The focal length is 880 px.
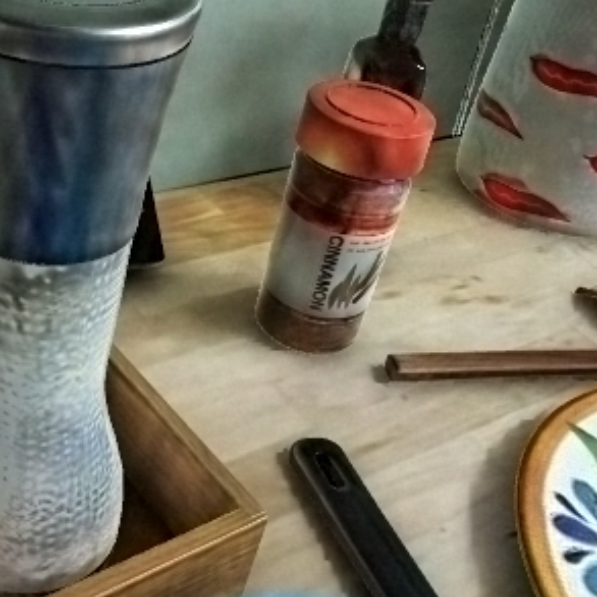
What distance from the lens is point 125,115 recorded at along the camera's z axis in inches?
7.46

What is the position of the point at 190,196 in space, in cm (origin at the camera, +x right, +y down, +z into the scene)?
(-6.7, -6.1, 53.8)

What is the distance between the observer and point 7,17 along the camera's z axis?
0.549ft

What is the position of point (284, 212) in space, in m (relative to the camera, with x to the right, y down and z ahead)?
(-0.008, -0.038, 0.413)

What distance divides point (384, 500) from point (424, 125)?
0.519ft

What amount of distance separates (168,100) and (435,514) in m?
0.229

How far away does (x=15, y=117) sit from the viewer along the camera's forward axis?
181 millimetres

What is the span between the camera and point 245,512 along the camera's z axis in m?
0.273

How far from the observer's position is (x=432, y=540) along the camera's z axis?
35.5cm

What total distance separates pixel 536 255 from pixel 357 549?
300mm

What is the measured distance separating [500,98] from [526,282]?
127 millimetres

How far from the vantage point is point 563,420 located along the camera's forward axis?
16.28 inches

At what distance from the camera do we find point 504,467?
15.85 inches

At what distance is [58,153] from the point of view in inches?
7.40

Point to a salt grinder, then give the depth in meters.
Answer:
[37, 463], 0.246 meters
